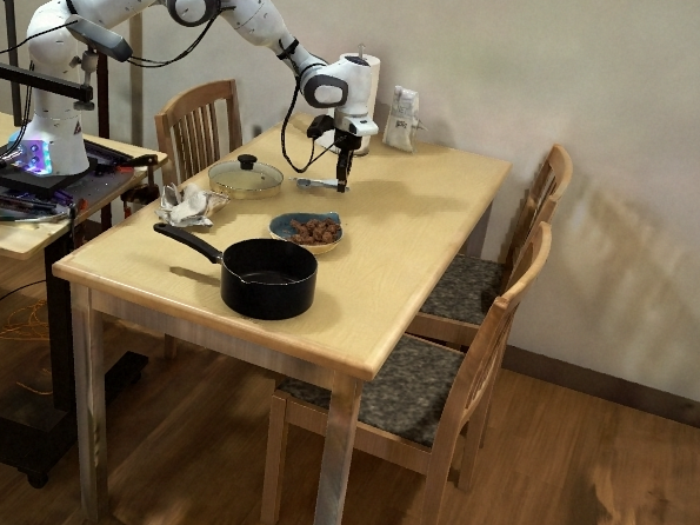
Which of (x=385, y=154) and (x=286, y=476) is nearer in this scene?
(x=286, y=476)

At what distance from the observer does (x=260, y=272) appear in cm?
189.3

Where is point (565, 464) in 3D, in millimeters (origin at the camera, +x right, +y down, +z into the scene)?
(669, 628, 2650)

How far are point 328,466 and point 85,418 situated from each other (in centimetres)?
64.8

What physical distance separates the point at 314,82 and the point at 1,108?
6.141ft

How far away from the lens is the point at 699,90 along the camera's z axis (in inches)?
97.75

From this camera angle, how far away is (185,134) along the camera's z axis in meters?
2.650

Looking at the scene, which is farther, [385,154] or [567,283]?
[567,283]

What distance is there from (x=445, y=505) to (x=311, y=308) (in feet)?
3.062

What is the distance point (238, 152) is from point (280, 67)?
1.686 ft

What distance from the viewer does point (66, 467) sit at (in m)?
2.357

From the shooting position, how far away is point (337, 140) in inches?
85.25

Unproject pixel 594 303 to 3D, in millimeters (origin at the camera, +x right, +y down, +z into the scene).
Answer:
(813, 136, 2858)

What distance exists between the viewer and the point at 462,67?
2693 mm

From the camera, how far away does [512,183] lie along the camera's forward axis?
2.789m

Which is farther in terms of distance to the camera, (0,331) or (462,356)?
(0,331)

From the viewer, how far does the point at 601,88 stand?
101.35 inches
